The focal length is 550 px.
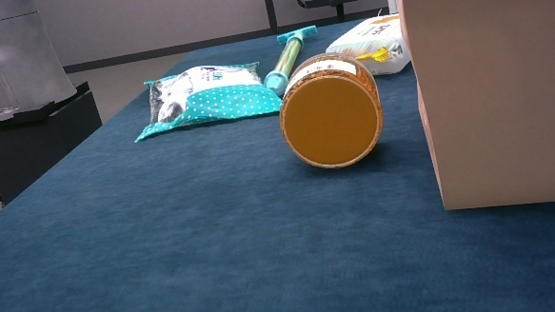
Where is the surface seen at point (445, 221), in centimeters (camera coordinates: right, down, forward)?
(10.3, 4.0, 33.6)

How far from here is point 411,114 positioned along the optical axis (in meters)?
0.528

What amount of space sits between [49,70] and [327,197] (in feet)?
2.133

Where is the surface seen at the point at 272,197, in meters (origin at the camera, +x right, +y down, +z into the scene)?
(-0.004, 0.031, 0.417)

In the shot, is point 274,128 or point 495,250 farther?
point 274,128

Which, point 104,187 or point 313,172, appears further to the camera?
point 104,187

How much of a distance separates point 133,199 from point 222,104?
202 millimetres

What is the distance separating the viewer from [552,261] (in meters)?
0.279

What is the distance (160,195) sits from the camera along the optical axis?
1.523 ft

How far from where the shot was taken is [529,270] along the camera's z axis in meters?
0.276

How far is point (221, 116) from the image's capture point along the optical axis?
62.4 centimetres

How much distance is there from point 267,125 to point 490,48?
0.311 meters

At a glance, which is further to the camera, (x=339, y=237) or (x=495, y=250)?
(x=339, y=237)

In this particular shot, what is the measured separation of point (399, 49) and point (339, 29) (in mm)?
419

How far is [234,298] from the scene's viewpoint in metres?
0.305

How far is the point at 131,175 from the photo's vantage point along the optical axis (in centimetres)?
52.4

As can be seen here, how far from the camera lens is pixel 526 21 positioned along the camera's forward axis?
0.297 metres
